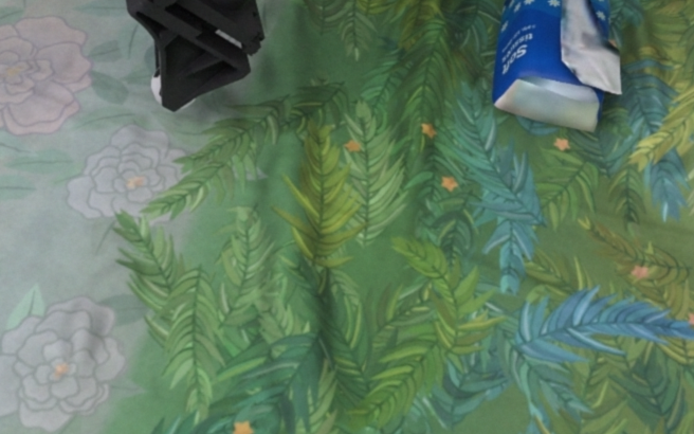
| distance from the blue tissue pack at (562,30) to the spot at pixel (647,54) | 8.2cm |
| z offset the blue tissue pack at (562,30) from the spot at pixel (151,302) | 14.8cm |
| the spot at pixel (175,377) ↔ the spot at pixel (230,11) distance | 24.4cm |
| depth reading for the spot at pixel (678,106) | 85.9cm |
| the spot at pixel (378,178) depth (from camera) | 81.0cm |
